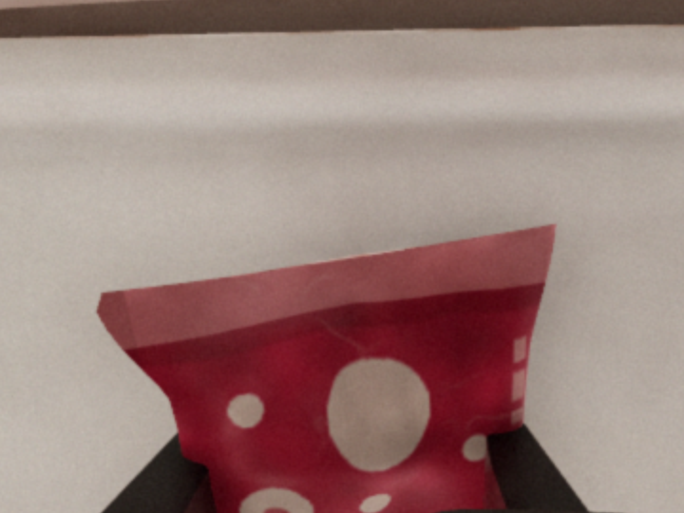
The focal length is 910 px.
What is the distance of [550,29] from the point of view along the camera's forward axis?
122 millimetres

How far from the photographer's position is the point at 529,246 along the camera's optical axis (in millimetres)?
111

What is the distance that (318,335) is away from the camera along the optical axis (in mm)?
114

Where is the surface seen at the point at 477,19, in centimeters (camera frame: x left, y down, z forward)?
(-2.3, -4.1, 15.6)

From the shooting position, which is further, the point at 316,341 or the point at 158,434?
the point at 158,434

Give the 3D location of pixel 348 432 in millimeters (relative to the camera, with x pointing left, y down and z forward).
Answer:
(-1, 23, 117)

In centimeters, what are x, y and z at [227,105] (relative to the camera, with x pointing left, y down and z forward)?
(1.7, -2.2, 13.7)

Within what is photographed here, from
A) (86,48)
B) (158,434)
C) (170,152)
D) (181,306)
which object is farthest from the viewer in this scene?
(158,434)

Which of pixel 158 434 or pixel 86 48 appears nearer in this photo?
pixel 86 48

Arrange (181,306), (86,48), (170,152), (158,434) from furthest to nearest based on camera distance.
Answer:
(158,434) > (170,152) > (86,48) > (181,306)

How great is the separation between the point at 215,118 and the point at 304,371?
48 mm

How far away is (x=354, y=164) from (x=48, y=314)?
0.061 meters

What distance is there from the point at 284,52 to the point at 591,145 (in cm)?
5.2

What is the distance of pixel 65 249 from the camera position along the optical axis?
158 mm

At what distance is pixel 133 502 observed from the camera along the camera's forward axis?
0.113 meters

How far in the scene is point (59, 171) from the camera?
0.153m

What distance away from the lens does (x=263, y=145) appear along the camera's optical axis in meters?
0.148

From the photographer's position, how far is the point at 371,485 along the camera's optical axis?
120 mm

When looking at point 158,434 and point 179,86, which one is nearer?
point 179,86

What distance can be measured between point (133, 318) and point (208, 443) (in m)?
0.022

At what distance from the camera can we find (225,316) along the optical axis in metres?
0.108

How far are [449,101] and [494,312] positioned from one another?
36 mm
